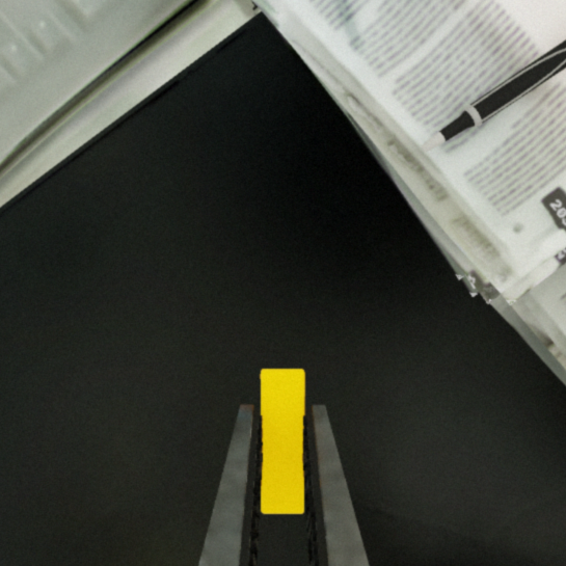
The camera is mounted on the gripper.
* **range offset the surface at (106,162) behind the surface at (237,538):** 16.5 centimetres.
* **real distance the black pen @ (512,85) to the surface at (281,192):** 12.8 centimetres.
* **more distant: the surface at (239,238) or the black pen @ (512,85):** The surface at (239,238).
* **the surface at (281,192) depth value:** 29.1 centimetres.
* **Euclidean the surface at (106,162)–the surface at (239,238):** 8.3 centimetres.
